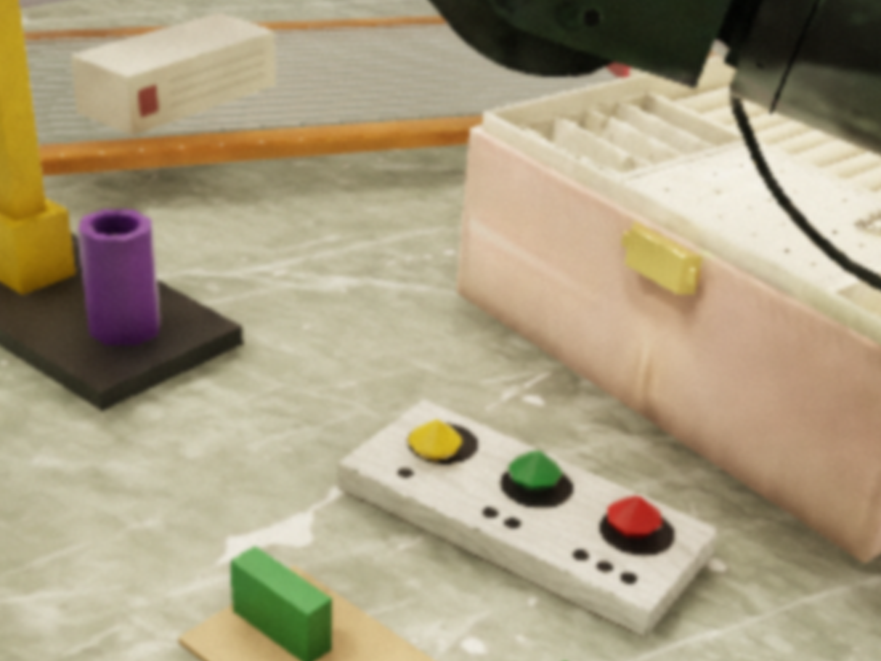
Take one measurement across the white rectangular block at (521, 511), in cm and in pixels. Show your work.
Real span ≈ 12.6 cm
Opposite edges: (366, 443), (687, 585)
Span in the image = √((687 − 366)² + (585 − 443)²) = 351 px
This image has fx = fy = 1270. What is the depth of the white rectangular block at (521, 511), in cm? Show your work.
Depth = focal length × real span ÷ span in the image = 1270 × 12.6 ÷ 351 = 45.6 cm
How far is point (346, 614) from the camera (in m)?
0.397
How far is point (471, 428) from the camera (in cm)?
47.0
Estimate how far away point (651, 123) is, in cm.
56.8
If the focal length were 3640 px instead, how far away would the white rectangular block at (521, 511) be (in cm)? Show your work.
Depth = focal length × real span ÷ span in the image = 3640 × 12.6 ÷ 351 = 130.7 cm
